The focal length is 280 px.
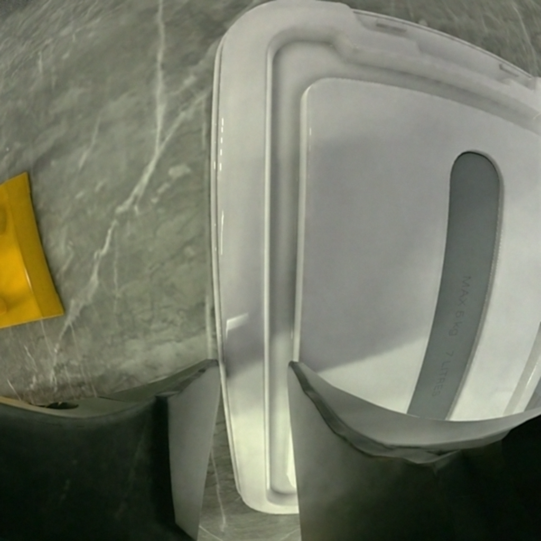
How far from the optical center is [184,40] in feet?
0.294

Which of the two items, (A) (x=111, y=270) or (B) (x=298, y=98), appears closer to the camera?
(B) (x=298, y=98)

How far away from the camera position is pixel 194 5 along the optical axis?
84 mm

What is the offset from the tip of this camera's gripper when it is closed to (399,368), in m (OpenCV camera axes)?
(0.065, 0.011, 0.007)

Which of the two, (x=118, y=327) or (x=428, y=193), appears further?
(x=118, y=327)

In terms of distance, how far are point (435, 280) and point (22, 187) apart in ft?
0.652

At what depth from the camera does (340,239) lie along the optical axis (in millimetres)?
96

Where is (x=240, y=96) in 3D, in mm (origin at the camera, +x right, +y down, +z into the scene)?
(-10, -59, 82)

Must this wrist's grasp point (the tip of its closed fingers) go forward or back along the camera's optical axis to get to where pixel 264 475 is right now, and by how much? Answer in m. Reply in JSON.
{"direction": "forward", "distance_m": 0.025}

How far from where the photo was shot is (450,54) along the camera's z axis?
81 millimetres

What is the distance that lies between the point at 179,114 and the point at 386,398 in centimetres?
15.6

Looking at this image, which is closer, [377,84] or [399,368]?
[377,84]

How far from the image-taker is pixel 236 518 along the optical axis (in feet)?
0.568

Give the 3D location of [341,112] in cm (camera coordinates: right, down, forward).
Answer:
(2.5, -5.5, 8.4)

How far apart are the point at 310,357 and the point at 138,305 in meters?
0.081

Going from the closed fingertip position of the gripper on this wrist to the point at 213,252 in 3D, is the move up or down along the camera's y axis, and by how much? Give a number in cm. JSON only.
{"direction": "up", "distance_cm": 3.9}

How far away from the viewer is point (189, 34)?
0.291 feet

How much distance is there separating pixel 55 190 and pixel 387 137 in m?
0.148

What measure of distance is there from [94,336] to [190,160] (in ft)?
0.335

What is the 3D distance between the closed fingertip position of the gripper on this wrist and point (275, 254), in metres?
0.040

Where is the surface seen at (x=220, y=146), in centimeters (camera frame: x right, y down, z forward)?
(-1.7, -4.2, 8.7)

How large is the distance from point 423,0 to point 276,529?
15.82 inches

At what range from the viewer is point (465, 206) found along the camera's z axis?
3.71 inches

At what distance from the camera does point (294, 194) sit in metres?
0.101

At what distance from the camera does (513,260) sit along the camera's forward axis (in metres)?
0.098
